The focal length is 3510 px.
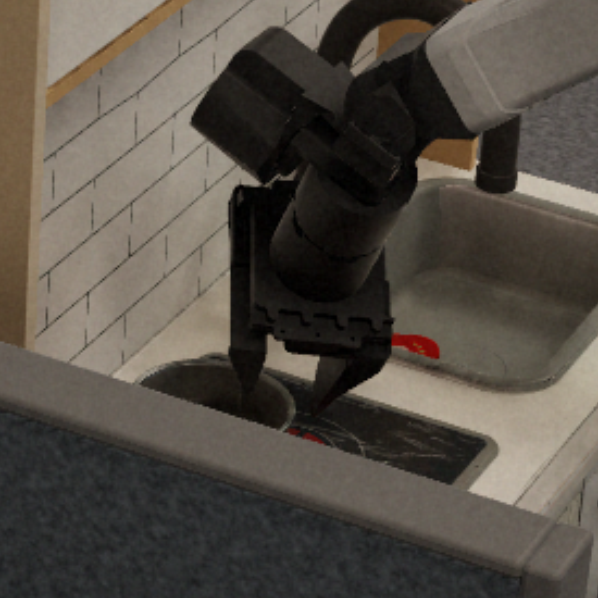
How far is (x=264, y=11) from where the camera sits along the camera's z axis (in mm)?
2159

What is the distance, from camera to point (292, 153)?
6.138 feet

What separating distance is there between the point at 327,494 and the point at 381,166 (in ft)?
1.02

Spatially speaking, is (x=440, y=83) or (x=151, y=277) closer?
(x=440, y=83)

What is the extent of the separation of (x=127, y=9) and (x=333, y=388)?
0.29m

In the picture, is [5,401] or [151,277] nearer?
[5,401]

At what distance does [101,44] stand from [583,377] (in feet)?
1.53

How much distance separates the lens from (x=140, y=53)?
6.585 ft

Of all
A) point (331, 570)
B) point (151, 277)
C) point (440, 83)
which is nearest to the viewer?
point (331, 570)

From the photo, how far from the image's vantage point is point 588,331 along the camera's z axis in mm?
2176

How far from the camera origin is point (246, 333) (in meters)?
1.96

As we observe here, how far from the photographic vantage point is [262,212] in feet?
6.45

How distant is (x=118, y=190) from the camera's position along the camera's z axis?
6.670 ft

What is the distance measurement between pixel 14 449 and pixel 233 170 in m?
0.58

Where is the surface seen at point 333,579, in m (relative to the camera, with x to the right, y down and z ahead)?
(0.016, 0.126, 1.578)

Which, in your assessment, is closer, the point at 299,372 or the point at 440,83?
the point at 440,83

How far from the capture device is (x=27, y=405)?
1.61 m

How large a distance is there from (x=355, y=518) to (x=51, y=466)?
15.7 centimetres

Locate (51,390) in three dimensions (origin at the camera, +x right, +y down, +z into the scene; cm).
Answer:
(-11.5, 4.2, 162.3)

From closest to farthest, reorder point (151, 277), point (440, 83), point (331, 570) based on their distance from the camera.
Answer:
point (331, 570) → point (440, 83) → point (151, 277)

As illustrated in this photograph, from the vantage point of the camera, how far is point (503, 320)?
2.32 meters

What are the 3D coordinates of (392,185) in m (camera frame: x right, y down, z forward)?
(0.050, -0.060, 1.864)

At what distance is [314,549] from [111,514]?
10.4 cm
